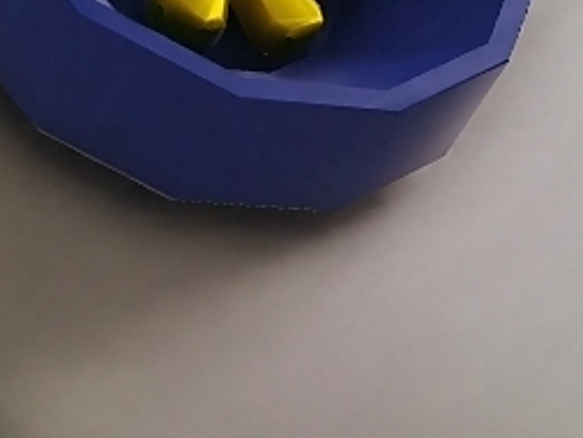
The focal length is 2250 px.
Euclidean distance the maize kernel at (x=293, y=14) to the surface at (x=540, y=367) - 4 cm
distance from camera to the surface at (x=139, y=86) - 20 cm
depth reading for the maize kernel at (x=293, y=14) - 22 cm
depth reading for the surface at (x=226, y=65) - 22 cm
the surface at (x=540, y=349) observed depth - 22 cm
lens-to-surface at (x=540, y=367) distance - 22 cm
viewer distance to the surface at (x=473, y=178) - 23 cm
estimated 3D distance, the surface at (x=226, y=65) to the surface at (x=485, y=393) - 4 cm
